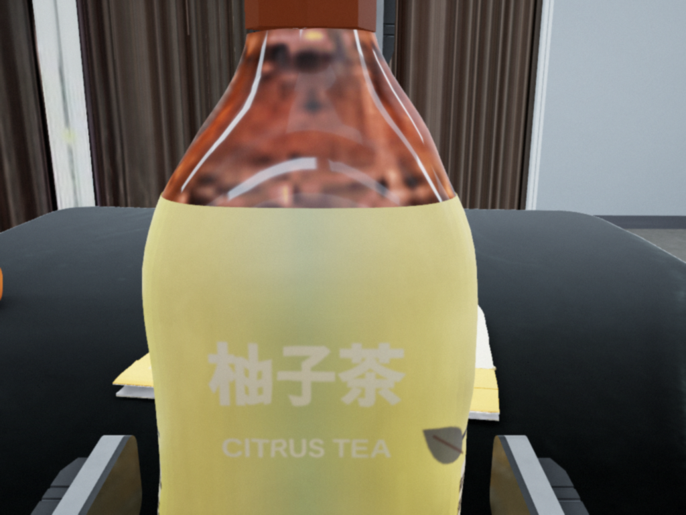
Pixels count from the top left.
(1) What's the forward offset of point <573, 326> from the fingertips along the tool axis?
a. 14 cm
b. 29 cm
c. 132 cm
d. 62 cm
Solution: b
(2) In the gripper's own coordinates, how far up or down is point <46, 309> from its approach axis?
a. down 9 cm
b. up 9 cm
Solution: a
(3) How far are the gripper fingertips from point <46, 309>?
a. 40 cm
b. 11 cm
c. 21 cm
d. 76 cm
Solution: a
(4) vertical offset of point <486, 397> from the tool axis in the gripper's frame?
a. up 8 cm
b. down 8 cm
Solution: b
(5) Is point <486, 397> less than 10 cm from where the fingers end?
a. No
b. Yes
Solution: a
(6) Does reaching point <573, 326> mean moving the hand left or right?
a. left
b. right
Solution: b
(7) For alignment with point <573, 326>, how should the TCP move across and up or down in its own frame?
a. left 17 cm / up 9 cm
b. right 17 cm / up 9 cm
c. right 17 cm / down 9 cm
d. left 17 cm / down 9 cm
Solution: c
